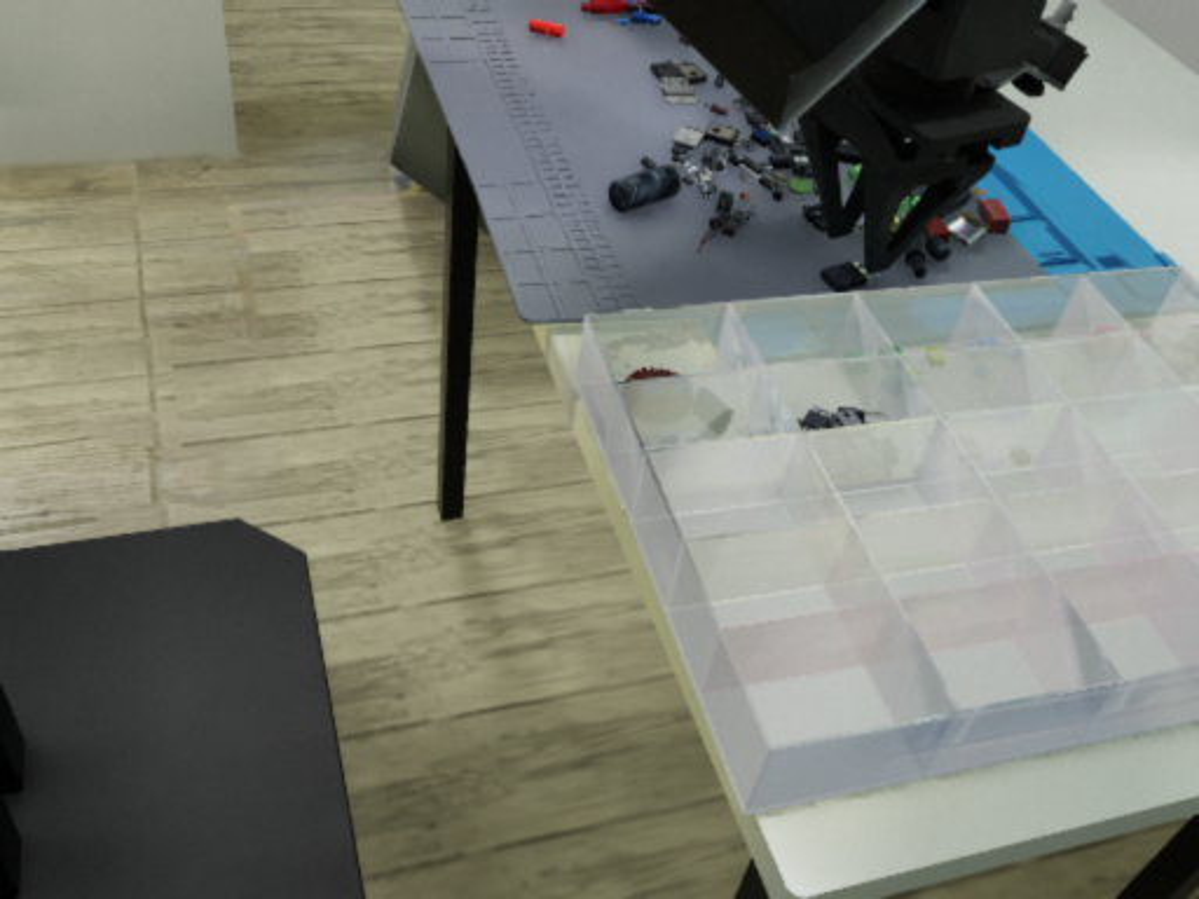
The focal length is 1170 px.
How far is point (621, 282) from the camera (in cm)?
62.2
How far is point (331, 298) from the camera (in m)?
1.914
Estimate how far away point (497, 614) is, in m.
1.494
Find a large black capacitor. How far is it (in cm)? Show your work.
Location: (626, 195)
Opposite edges: (608, 200), (678, 177)
Size in pixels = sqrt((678 - 608)^2 + (200 - 177)^2) = 74 px
Actual size ≈ 4.3 cm
Depth = focal length * actual size / size in pixels = 1170 * 4.3 / 74 = 68.0 cm
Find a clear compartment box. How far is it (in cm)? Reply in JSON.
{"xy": [888, 556], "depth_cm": 48.3}
